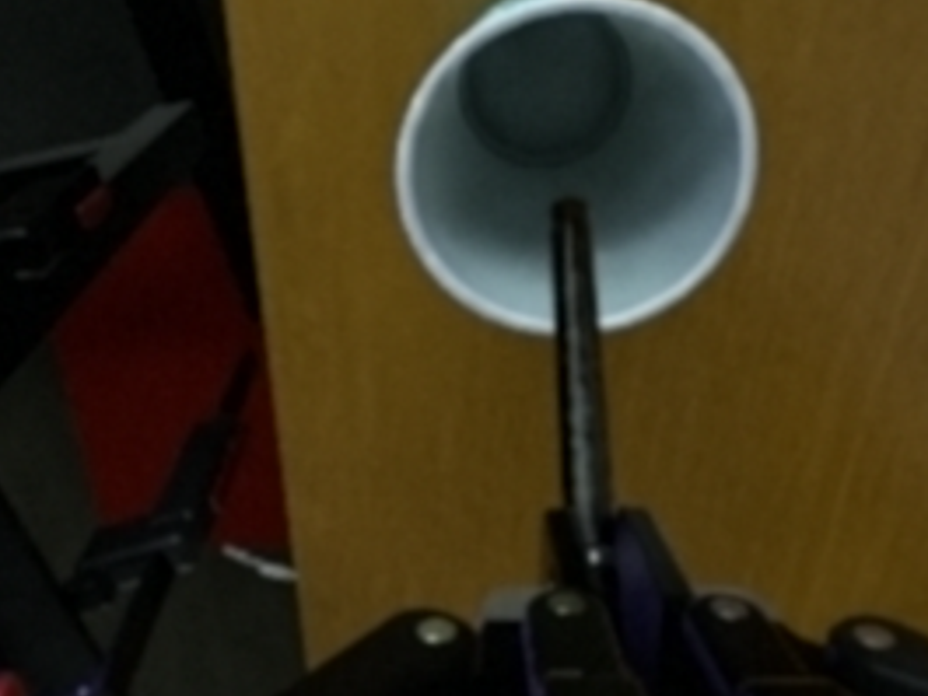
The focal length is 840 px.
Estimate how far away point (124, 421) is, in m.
1.297
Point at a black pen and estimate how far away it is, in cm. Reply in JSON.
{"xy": [572, 243], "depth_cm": 19.8}
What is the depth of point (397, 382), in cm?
40.4
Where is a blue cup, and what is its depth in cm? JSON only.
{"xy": [663, 131], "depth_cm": 28.9}
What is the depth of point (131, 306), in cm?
120.5
